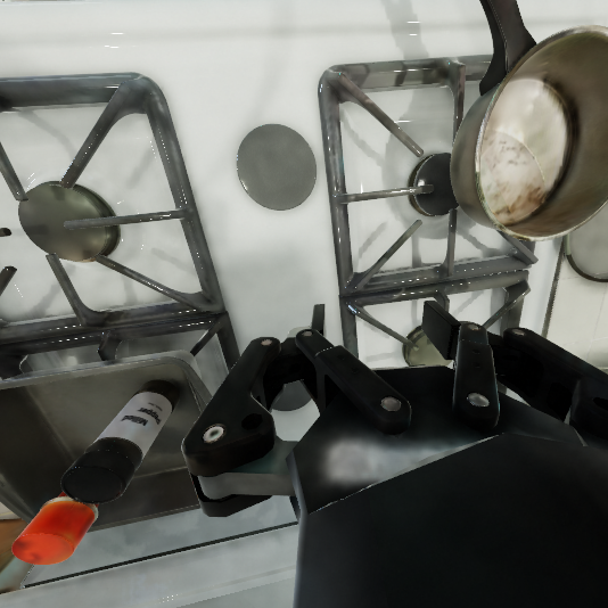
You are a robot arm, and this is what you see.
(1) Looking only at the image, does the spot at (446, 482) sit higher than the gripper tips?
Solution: No
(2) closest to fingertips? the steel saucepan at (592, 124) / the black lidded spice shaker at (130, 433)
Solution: The black lidded spice shaker
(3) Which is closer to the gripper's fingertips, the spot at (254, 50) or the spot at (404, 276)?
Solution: The spot at (404, 276)
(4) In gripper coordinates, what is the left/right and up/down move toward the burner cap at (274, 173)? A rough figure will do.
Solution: Left: 3 in and up: 4 in
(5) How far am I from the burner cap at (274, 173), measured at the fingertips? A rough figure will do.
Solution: Roughly 7 in
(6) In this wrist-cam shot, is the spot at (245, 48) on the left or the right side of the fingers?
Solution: Left
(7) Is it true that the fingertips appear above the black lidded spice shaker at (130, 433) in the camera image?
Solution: Yes
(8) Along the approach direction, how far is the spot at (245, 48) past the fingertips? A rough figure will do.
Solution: Roughly 6 in
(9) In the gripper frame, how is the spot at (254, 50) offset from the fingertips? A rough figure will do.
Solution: Left: 4 in, up: 8 in and forward: 6 in
